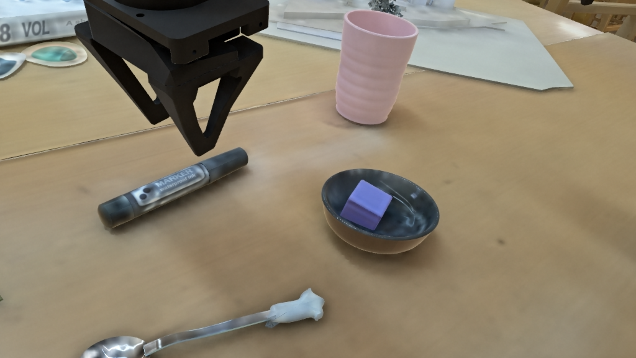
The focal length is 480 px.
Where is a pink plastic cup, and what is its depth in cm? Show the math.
Pixel: (366, 91)
Endpoints: (349, 119), (385, 12)
Size in pixels = √((385 - 349)² + (119 - 12)²) = 113 px
Real size ≈ 12.2 cm
Depth = focal length × real size / size in pixels = 480 × 12.2 / 113 = 51.8 cm
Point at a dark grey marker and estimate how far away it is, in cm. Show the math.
Pixel: (150, 196)
Endpoints: (100, 218), (207, 171)
Size in pixels = √((207 - 100)² + (218 - 171)²) = 117 px
Real size ≈ 8.7 cm
Depth = focal length × real size / size in pixels = 480 × 8.7 / 117 = 35.7 cm
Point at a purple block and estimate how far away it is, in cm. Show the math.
Pixel: (364, 211)
Endpoints: (356, 223), (376, 187)
Size in pixels = √((376 - 356)² + (223 - 187)²) = 41 px
Real size ≈ 3.3 cm
Depth = focal length × real size / size in pixels = 480 × 3.3 / 41 = 38.6 cm
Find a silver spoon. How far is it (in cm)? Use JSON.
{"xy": [295, 312], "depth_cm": 29.6}
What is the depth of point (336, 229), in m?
0.349
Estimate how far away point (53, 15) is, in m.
0.545
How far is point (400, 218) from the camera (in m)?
0.380
